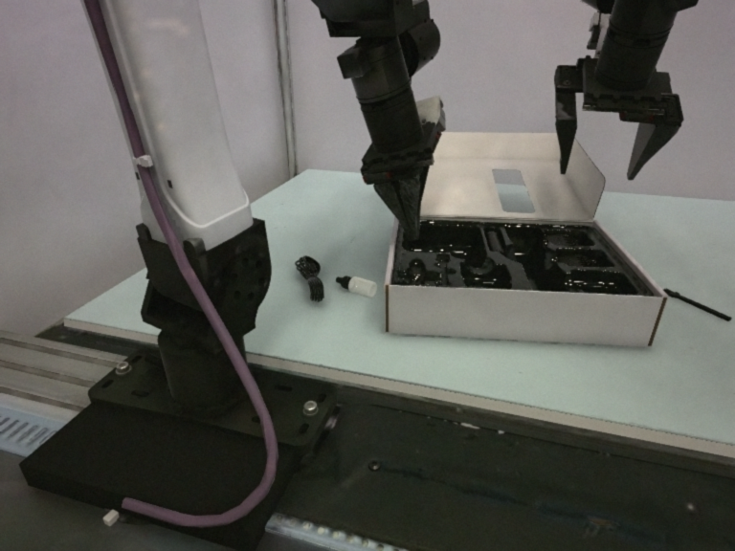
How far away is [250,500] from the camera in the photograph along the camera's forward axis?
0.912ft

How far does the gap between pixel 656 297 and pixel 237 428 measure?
0.400 metres

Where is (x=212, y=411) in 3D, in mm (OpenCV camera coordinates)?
(-118, 104, 365)

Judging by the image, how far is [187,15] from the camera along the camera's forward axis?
27.2cm

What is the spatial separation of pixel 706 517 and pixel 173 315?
39.6 centimetres

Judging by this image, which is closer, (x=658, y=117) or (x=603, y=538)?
(x=603, y=538)

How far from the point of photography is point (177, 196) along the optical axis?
11.75 inches

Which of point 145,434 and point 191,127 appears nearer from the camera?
point 191,127

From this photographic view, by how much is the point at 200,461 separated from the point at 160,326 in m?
0.103

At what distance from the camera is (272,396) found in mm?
389

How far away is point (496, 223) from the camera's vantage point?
0.653 meters

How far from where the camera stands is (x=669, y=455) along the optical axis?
388 mm

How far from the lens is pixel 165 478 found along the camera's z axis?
0.322 meters

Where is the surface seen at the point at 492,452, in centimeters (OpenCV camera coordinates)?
(9.5, 13.5, 36.4)

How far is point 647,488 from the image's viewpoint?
1.101 feet

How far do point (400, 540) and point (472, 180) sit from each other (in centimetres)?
57.3

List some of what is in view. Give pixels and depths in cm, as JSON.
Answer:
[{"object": "white cardboard box", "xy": [485, 177], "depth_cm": 76.5}, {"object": "small oil bottle", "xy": [367, 291], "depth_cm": 57.3}]

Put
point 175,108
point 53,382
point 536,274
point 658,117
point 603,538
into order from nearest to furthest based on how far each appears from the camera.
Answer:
point 175,108 → point 603,538 → point 53,382 → point 658,117 → point 536,274
